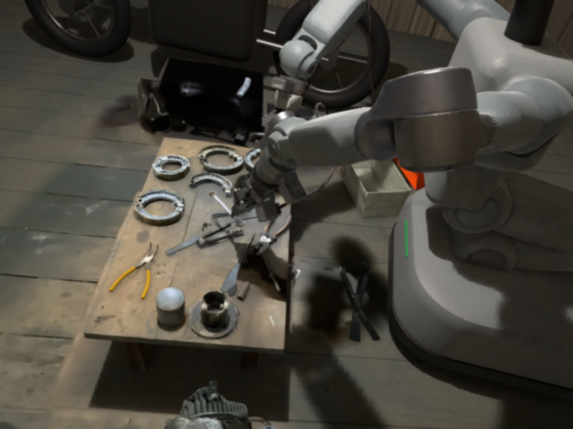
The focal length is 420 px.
**i need the depth for the yellow handled bent-nose pliers at [141, 264]**
Roughly 38.8 inches

**What's the z-distance of the hollow grey metal cylinder at [213, 308] from the camera?**
Roughly 36.2 inches

**distance from the silver piston at [170, 313] to the hollow grey metal cylinder at [213, 308]?**
Roughly 3.9 inches

**How far apart are the point at [441, 182] and the yellow handled bent-nose pliers at [141, 264] in real space, point to point?**
Roughly 28.7 inches

**I want to know how far the point at [376, 370] is from the camera.**
Roughly 44.6 inches

**From this vantage point, how far off is the silver piston at [170, 313]?**
Roughly 33.8 inches

**Need the farther of the point at [60, 285] and the point at [441, 182] from the camera.**
The point at [60, 285]

**How far is the point at [452, 128] located from the point at [376, 370]?**
Roughly 34.1 inches

